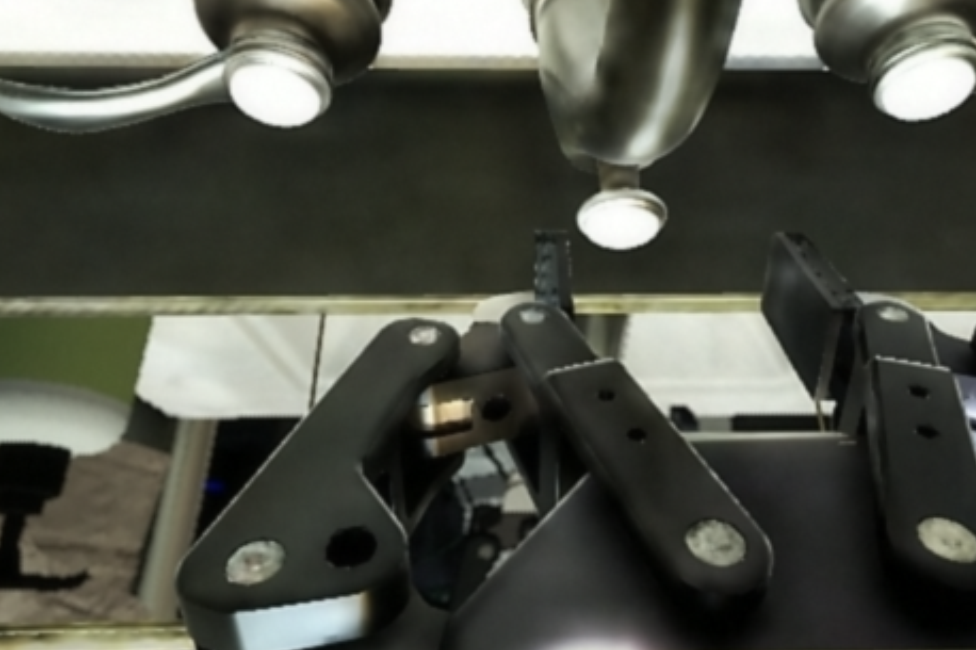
Before grasping the faucet handle at <263, 62>, does the gripper need to go left? Answer: yes
lateral delta fingertips to the spot at pixel <789, 380>
[cm] No need to be exact. Answer: The TCP must translate sideways to align with the spot at pixel <789, 380>, by 5cm to the right.
How far in front of the tool tip does the white-capped metal knob sit along the tool axis, ignoring sideways offset? [cm] No need to be exact. Answer: Ignoring sideways offset, the white-capped metal knob is ahead of the fingertips along the gripper's pointing direction by 4cm.
